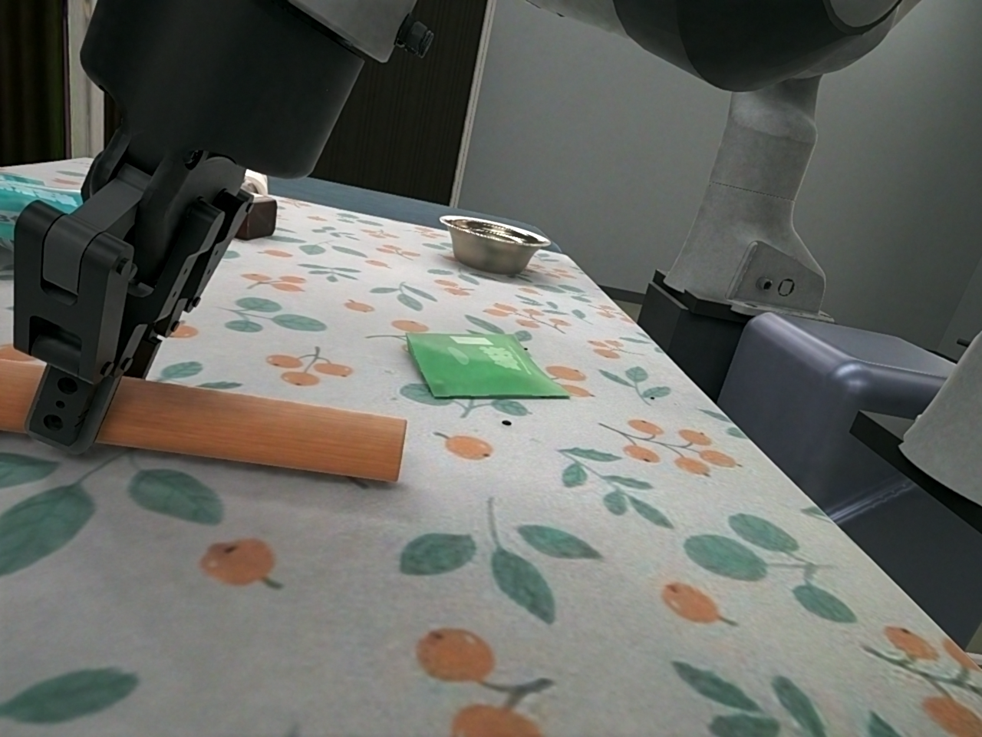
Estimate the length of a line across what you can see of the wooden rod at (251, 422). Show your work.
Real span ~ 2.6 cm
Edge pixels: (246, 462), (255, 396)
Span in the image = sqrt((255 - 246)**2 + (462 - 396)**2) = 67 px
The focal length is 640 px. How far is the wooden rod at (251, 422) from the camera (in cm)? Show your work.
Distance = focal length * real span / span in the image = 640 * 2.6 / 67 = 24.8 cm
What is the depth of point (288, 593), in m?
0.203
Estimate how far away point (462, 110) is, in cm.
187.0
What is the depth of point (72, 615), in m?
0.178
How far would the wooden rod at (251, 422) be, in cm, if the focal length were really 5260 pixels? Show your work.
Distance = focal length * real span / span in the image = 5260 * 2.6 / 67 = 204.1 cm
